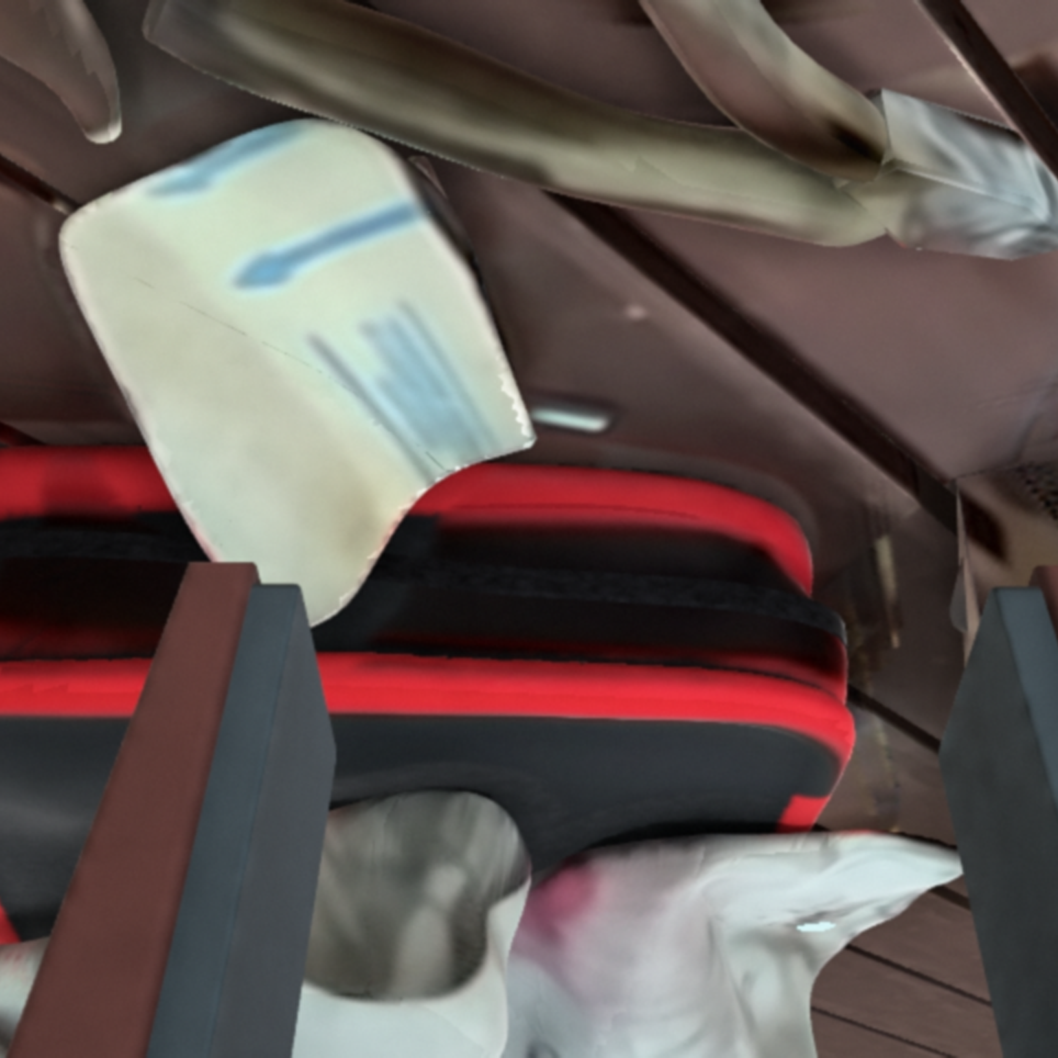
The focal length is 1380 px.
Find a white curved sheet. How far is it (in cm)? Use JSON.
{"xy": [274, 338], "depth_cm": 26.8}
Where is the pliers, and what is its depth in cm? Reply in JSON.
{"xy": [375, 76], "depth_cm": 20.7}
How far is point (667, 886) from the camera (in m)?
0.324
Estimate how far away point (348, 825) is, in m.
0.308
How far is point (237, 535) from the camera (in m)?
0.268
